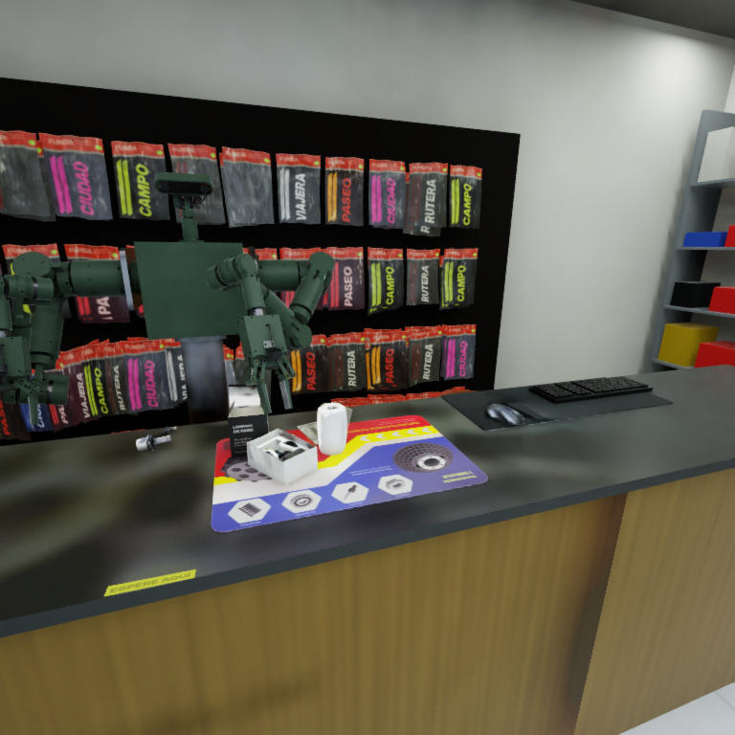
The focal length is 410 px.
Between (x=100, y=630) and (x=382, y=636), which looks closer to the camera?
(x=100, y=630)

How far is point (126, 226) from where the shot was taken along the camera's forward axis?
207.6 cm

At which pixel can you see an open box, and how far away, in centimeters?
[283,472], 87.2 centimeters

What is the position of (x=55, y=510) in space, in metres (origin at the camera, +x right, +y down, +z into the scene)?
(-0.615, 0.282, 0.798)

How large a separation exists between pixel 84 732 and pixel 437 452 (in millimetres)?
858

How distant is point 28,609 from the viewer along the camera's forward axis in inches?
22.94

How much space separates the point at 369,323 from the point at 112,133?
165.1 centimetres

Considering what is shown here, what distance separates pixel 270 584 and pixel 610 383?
1.361m

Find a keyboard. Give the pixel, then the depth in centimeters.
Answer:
(550,395), 138.4 centimeters

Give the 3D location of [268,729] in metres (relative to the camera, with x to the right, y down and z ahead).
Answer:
(-0.205, 0.749, 0.838)

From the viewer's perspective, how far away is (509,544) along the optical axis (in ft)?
2.975

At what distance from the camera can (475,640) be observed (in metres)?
0.963

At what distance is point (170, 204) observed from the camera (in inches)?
83.00

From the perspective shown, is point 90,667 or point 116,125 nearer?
point 90,667

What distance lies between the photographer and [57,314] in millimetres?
1196

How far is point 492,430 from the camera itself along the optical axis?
45.81 inches

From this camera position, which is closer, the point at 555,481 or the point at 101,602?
the point at 101,602

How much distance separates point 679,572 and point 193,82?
2.797 meters

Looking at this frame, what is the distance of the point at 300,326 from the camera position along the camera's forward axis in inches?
46.49
